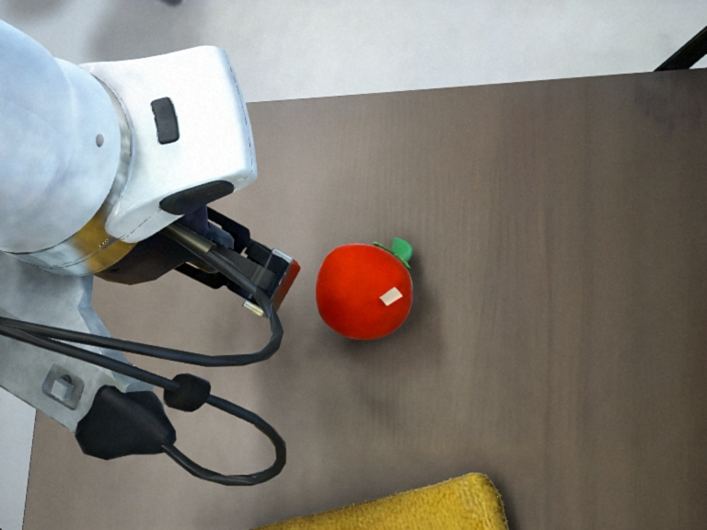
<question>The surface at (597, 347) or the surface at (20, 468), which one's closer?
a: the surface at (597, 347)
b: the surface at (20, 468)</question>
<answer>a: the surface at (597, 347)</answer>
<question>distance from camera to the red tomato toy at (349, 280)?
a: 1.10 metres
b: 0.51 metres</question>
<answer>a: 1.10 metres</answer>
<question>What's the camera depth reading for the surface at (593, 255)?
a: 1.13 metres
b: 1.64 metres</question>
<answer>a: 1.13 metres</answer>
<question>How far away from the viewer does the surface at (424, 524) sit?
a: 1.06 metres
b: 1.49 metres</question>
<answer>a: 1.06 metres</answer>
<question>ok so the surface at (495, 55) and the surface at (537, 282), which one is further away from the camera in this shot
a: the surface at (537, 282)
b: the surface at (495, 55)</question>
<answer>b: the surface at (495, 55)</answer>
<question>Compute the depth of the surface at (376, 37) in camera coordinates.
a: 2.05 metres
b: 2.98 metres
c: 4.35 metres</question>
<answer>a: 2.05 metres</answer>
